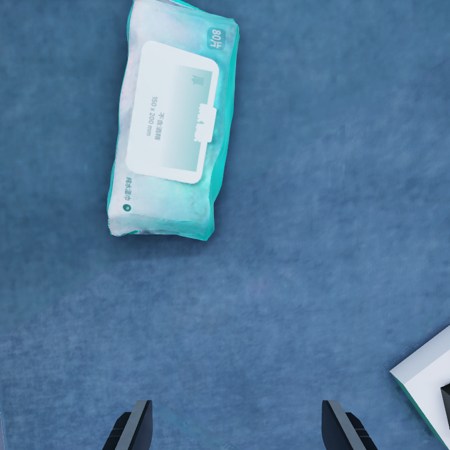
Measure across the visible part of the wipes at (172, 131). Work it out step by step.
Physical span ≈ 19.9 cm
Opposite edges: (161, 234), (187, 2)
Apparent span = √((187 − 161)² + (234 − 2)²) = 233 px
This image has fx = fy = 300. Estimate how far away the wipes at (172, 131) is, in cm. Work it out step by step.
Distance from the camera = focal length × physical span ÷ apparent span = 300 × 19.9 ÷ 233 = 25.6 cm
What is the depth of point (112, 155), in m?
0.29
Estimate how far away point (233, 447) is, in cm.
33.9
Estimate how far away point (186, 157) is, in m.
0.25
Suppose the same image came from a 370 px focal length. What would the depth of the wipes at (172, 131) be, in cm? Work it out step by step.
Distance from the camera = focal length × physical span ÷ apparent span = 370 × 19.9 ÷ 233 = 31.6 cm
